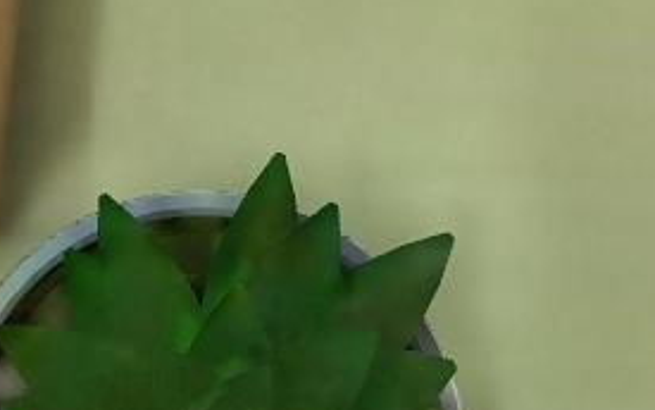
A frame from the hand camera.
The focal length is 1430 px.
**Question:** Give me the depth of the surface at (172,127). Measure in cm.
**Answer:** Approximately 20.6 cm

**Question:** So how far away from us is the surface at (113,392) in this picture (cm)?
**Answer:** Approximately 13.6 cm

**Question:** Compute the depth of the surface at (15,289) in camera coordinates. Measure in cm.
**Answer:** Approximately 15.2 cm

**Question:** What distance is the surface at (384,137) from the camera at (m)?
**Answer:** Approximately 0.209 m

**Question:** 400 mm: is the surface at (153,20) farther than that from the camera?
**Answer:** No

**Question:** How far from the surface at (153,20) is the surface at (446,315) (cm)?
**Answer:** Approximately 6.1 cm

